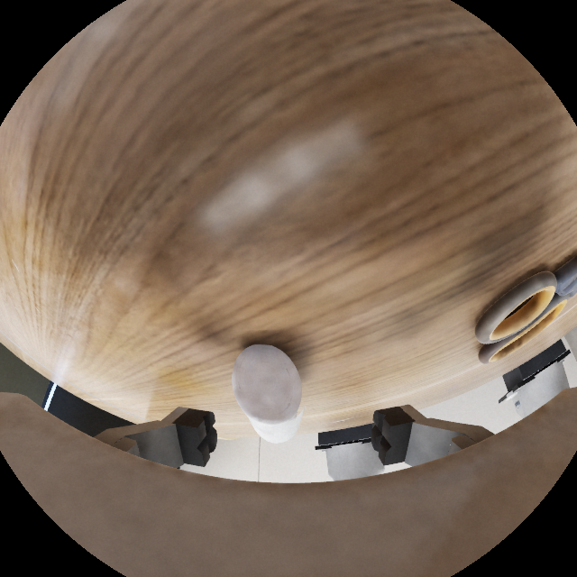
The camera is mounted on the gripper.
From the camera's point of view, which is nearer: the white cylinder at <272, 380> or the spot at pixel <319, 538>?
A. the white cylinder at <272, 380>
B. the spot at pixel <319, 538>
B
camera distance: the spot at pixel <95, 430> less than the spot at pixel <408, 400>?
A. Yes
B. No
B
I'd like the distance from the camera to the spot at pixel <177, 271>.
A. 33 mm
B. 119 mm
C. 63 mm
C
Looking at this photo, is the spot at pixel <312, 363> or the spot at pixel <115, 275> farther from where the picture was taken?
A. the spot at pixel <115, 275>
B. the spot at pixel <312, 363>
B
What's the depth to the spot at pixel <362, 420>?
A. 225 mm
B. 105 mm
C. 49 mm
A
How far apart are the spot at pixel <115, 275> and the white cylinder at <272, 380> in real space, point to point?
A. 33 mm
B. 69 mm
B
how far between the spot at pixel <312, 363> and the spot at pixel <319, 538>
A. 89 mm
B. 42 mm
A
